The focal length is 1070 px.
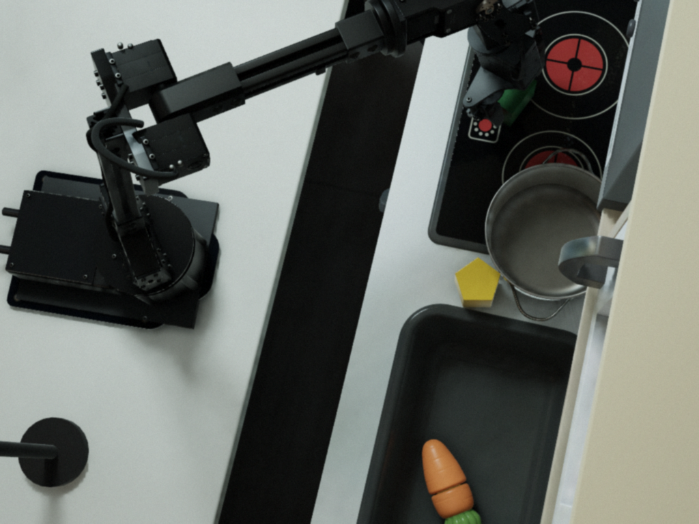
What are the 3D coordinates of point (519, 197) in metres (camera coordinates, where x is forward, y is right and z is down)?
(0.976, 0.155, -0.059)

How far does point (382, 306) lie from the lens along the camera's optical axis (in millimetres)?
975

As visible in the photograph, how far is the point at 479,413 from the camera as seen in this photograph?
1.005m

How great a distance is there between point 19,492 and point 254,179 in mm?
402

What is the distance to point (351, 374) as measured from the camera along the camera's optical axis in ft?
3.168

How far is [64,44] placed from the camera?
1184 mm

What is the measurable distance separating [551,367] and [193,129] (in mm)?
426

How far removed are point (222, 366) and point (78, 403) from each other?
15.5cm

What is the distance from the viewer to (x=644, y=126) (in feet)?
2.235

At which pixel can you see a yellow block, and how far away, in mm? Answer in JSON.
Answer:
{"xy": [480, 286], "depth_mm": 931}

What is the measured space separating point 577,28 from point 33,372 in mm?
648

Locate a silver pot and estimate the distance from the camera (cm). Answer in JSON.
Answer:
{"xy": [516, 209], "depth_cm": 97.7}

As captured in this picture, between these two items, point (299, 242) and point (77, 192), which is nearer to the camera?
point (77, 192)

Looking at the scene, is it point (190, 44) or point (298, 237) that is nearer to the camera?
point (190, 44)

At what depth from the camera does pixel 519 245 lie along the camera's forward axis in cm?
97.0

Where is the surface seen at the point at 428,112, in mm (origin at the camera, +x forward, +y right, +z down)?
(1008, 74, -141)

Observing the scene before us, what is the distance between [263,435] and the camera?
4.971 ft

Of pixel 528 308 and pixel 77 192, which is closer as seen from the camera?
pixel 528 308

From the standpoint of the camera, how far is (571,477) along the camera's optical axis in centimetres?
65.2
